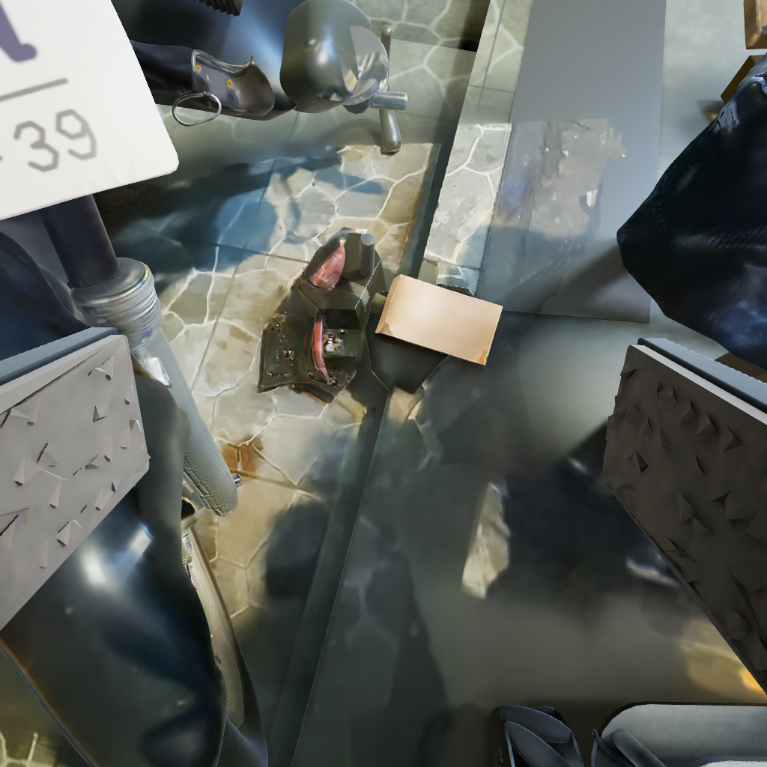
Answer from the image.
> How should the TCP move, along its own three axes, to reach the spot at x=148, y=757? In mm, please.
left: 145 millimetres, then down: 285 millimetres, then forward: 121 millimetres
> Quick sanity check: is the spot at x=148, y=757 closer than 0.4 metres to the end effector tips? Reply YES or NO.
YES
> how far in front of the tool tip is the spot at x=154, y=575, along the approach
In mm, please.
approx. 169 millimetres
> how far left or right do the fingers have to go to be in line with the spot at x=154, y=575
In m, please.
left: 0.148 metres
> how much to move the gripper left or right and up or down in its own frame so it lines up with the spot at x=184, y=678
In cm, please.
left: 12.6 centimetres, then down: 24.7 centimetres
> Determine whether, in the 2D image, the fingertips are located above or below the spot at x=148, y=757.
above
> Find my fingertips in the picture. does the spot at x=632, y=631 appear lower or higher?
lower
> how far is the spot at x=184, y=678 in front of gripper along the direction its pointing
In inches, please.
approx. 5.7 inches
